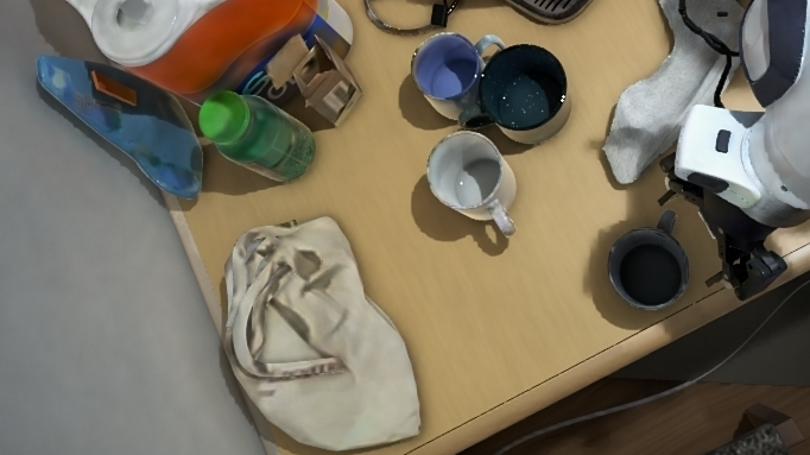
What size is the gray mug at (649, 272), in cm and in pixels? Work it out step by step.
True size ≈ 9.0 cm
Endpoints: (638, 228), (658, 308)
Apparent size = √((658 - 638)² + (308 - 228)²) = 82 px
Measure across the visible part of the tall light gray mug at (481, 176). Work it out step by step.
True size ≈ 8.7 cm
Endpoints: (462, 213), (496, 148)
Apparent size = √((496 - 462)² + (213 - 148)²) = 73 px
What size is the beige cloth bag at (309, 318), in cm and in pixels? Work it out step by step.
True size ≈ 28.4 cm
Endpoints: (289, 222), (338, 451)
Apparent size = √((338 - 289)² + (451 - 222)²) = 234 px
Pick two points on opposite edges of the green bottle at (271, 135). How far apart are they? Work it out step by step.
True size ≈ 8.2 cm
Endpoints: (252, 170), (285, 112)
Apparent size = √((285 - 252)² + (170 - 112)²) = 67 px
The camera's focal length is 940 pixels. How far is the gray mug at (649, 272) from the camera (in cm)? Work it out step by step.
Distance = focal length · true size / apparent size = 940 · 9.0 / 82 = 103.2 cm
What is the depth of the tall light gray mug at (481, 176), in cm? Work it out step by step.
Distance = focal length · true size / apparent size = 940 · 8.7 / 73 = 112.0 cm
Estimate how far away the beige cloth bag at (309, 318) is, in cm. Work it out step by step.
Distance = focal length · true size / apparent size = 940 · 28.4 / 234 = 114.1 cm
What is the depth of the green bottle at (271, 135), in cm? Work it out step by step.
Distance = focal length · true size / apparent size = 940 · 8.2 / 67 = 115.0 cm
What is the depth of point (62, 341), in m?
0.898
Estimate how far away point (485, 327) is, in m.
1.144
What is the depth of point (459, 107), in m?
1.141
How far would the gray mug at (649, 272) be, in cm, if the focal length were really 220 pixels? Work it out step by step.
Distance = focal length · true size / apparent size = 220 · 9.0 / 82 = 24.1 cm
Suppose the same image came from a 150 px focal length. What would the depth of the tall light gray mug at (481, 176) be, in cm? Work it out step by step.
Distance = focal length · true size / apparent size = 150 · 8.7 / 73 = 17.9 cm
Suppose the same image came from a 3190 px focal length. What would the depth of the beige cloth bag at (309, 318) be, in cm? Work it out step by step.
Distance = focal length · true size / apparent size = 3190 · 28.4 / 234 = 387.2 cm
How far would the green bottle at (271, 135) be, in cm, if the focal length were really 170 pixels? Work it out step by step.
Distance = focal length · true size / apparent size = 170 · 8.2 / 67 = 20.8 cm
